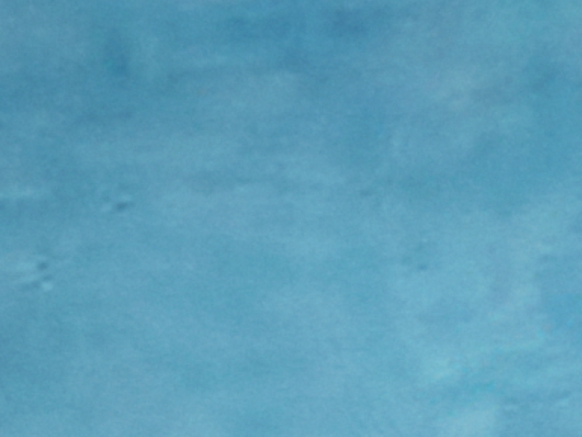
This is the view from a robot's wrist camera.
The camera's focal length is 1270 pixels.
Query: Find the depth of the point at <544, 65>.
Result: 23.0 cm
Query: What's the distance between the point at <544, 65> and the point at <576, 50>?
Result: 0.6 cm
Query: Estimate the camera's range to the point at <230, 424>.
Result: 28.9 cm
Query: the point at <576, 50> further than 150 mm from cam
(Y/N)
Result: Y
